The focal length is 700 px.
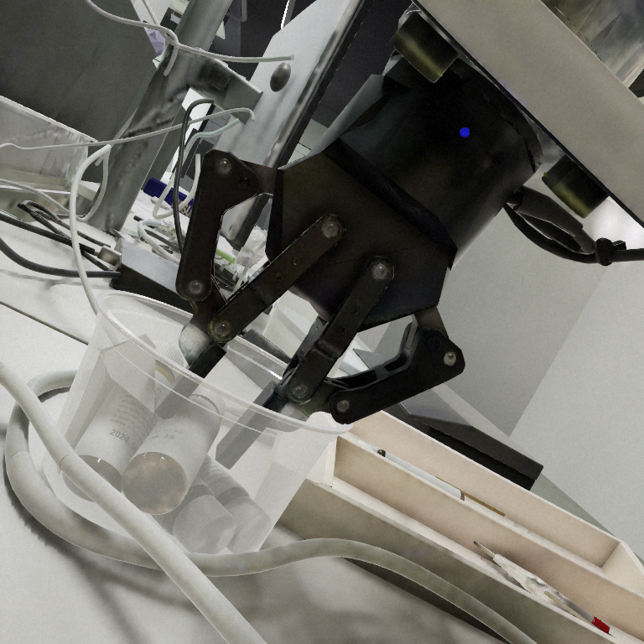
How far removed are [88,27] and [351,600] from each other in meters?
1.256

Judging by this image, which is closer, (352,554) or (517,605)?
(352,554)

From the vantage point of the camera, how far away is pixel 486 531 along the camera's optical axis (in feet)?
1.443

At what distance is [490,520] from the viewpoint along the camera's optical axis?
439 mm

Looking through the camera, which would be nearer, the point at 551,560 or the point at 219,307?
the point at 219,307

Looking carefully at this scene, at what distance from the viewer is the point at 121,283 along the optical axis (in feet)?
2.296

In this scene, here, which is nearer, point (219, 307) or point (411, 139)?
point (411, 139)

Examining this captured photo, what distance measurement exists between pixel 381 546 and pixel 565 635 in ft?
0.344

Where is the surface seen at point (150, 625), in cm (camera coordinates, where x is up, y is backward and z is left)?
(-9.7, -22.5, 5.5)

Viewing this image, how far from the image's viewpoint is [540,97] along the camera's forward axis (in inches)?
7.60

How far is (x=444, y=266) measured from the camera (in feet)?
0.925

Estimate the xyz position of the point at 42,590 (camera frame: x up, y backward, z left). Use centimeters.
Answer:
(-8.2, -21.4, 8.5)

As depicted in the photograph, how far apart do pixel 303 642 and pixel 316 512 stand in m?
0.094

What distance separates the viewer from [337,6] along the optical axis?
0.848m

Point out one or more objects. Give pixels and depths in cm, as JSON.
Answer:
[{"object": "dark flat slab", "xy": [453, 412], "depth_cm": 70.4}]

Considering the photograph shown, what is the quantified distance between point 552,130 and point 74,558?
0.671 ft

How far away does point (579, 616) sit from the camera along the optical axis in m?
0.409

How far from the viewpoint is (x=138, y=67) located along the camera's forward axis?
1.836 meters
